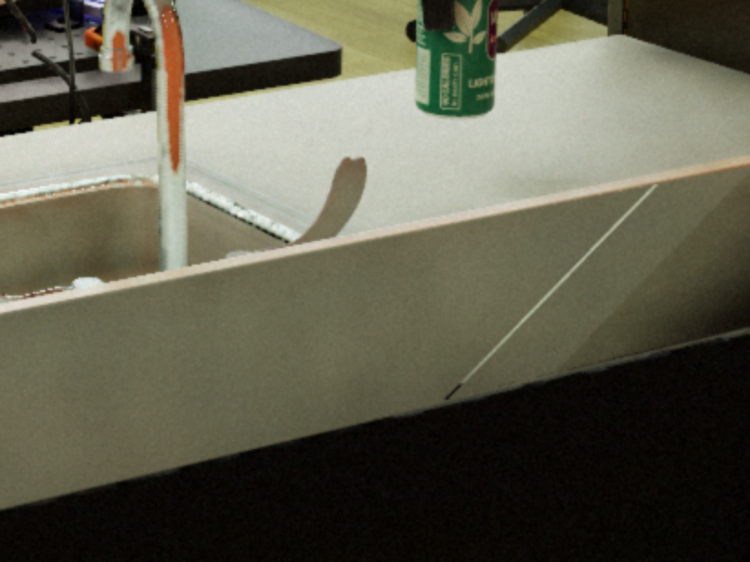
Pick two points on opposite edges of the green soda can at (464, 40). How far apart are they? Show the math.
Real size ≈ 5.6 cm
Opposite edges: (416, 39), (496, 42)
Apparent size = √((496 − 416)² + (42 − 39)²) = 80 px
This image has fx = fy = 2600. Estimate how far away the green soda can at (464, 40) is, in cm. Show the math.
Distance from the camera = focal length × real size / apparent size = 2600 × 5.6 / 80 = 182.0 cm
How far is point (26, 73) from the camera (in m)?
2.165
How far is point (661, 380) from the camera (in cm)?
155.1
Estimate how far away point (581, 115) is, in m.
2.046
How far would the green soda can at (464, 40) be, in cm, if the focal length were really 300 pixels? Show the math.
Distance from the camera = focal length × real size / apparent size = 300 × 5.6 / 80 = 21.0 cm
